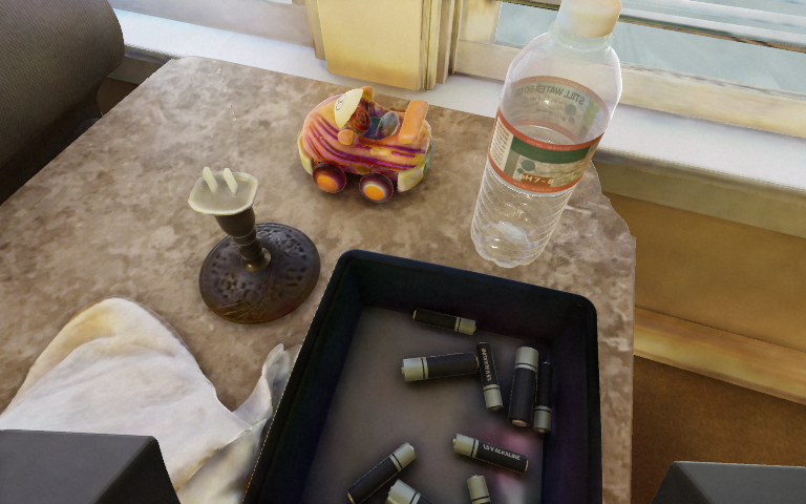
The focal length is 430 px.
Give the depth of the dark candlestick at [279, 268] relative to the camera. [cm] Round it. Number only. 33
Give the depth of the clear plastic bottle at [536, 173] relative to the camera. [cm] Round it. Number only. 26
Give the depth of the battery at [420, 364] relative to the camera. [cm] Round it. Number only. 28
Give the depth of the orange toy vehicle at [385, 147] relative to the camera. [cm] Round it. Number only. 36
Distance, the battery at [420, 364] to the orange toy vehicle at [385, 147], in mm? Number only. 182
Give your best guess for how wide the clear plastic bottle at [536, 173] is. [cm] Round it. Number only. 6
